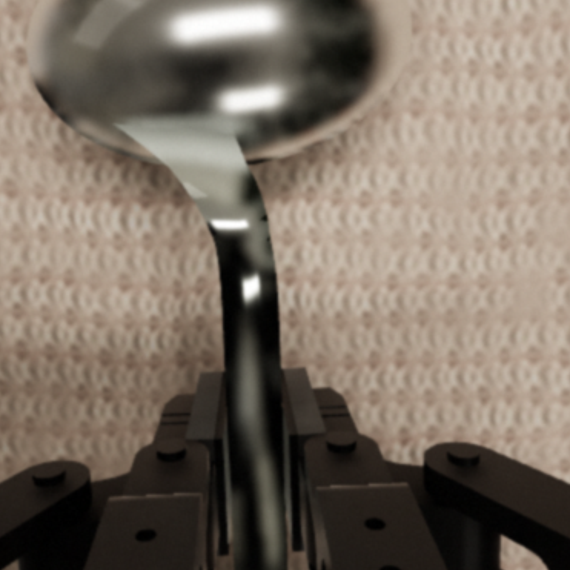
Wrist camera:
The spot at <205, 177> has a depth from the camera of 11.7 cm.
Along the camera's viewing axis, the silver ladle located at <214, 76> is 12.0 cm out.
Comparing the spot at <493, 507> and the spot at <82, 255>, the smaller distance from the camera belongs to the spot at <493, 507>.
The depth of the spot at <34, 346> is 18.5 cm.
